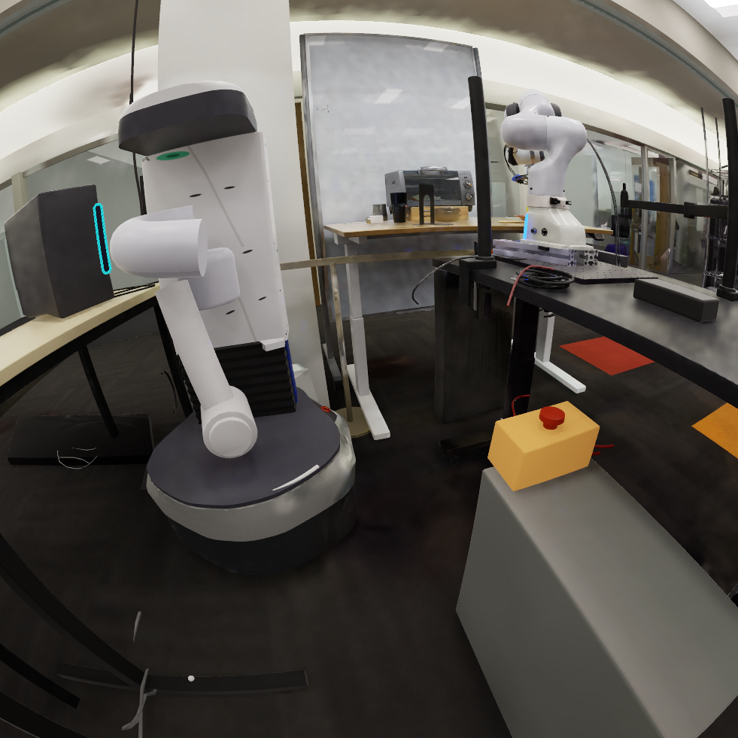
**How much farther into the scene does pixel x=398, y=292 lie than pixel x=225, y=502, in feet?**
It's 4.3 ft farther away.

**Can you tell me whether pixel x=427, y=487 or pixel x=429, y=362 is closer to the camera?**
Pixel x=427, y=487, it seems.

**Are the camera and pixel x=383, y=106 separated by more than 2.2 ft? Answer yes or no.**
yes

**From the camera's point of view, is pixel x=438, y=243 more than 10 ft away? Answer yes or no.**
no

**What's the depth of pixel x=680, y=323 in this frame, in feet?**
Somewhere near 1.4 ft.

**Estimate the real-world distance between pixel x=383, y=106 and pixel x=398, y=292. Use feet.**
~3.5 ft

